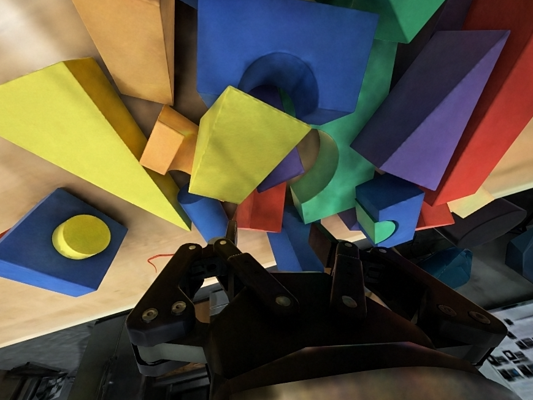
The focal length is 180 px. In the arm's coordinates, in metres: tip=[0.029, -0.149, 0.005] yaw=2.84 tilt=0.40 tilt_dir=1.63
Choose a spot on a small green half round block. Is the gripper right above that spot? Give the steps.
Small green half round block: pixel (384, 229)
Where the gripper would land: (264, 207)
Offset right in the image ≈ 0.114 m
Offset up in the image ≈ -0.006 m
Image right, in the arm's axes = (cos(yaw), sin(yaw)) = (cos(2.84), sin(2.84)) = (-0.955, 0.297)
Image up, in the arm's axes = (-sin(yaw), cos(yaw)) = (-0.297, -0.955)
Move = offset right × image right + offset up × image up = 0.114 × (-0.955, 0.297) + (-0.006) × (-0.297, -0.955) = (-0.107, 0.040) m
New position = tip + move = (0.029, -0.149) + (-0.107, 0.040) = (-0.078, -0.109) m
Distance to move = √((-0.107)² + 0.040²) = 0.114 m
Lined up (within 0.02 m)? 0.114 ≥ 0.02, so no
